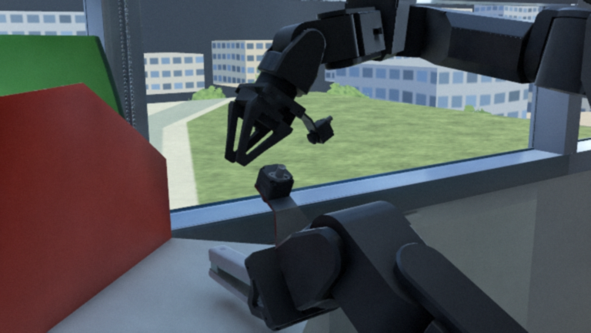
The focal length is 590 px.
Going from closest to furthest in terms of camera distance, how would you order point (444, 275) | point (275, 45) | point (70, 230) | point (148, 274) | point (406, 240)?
point (444, 275)
point (406, 240)
point (70, 230)
point (148, 274)
point (275, 45)

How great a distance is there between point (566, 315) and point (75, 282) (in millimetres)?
1603

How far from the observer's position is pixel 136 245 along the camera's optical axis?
0.78 m

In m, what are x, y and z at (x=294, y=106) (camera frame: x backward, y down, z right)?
(-0.742, -0.076, -0.001)

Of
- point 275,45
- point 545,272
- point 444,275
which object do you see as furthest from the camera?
point 545,272

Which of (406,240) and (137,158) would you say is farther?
(137,158)

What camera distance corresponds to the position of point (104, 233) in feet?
2.29

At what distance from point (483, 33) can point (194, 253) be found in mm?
517

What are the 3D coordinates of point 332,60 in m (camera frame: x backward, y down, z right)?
(-0.785, -0.142, 0.050)

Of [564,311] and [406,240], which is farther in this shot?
[564,311]

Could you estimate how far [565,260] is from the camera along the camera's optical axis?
1.73m

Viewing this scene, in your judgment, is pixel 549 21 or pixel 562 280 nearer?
pixel 549 21

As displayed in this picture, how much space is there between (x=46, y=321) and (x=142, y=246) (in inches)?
8.02

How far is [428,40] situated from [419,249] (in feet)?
2.12

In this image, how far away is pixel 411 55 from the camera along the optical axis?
1.01 meters

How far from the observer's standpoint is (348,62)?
0.80 meters

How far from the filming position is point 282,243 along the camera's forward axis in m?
0.48

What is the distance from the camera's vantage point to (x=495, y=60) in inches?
32.79

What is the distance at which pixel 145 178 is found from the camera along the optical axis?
0.79 meters

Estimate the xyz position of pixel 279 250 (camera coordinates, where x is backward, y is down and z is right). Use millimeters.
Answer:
(-480, 69, -13)

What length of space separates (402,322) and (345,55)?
18.65 inches

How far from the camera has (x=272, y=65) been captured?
29.57 inches

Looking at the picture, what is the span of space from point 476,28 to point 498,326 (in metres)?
0.58
